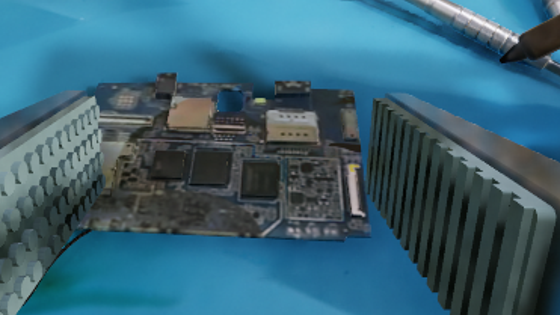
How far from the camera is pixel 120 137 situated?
15.5 centimetres

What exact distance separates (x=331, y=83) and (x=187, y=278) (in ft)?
0.303

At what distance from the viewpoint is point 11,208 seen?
0.202 feet

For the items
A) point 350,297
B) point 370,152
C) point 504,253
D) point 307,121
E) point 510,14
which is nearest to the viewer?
point 504,253

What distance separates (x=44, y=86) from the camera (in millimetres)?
172

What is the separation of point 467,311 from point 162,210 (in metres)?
0.096

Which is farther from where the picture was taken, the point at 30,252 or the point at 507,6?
the point at 507,6

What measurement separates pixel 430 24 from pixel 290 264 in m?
0.130

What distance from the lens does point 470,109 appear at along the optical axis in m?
0.180

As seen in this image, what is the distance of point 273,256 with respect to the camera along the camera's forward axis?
0.451 ft

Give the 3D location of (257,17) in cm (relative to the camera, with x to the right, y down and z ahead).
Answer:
(-1.0, -6.0, 20.6)

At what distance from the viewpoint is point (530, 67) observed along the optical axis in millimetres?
193

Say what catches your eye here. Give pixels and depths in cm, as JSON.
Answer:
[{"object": "silver screwdriver", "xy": [429, 3], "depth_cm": 20.1}, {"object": "circuit board", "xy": [280, 168], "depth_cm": 15.2}]

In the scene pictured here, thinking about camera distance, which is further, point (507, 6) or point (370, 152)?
point (507, 6)

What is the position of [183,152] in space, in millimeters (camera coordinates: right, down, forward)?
(-31, -1, 152)

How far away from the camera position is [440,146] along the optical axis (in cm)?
7.2

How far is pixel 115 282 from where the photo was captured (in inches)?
5.08
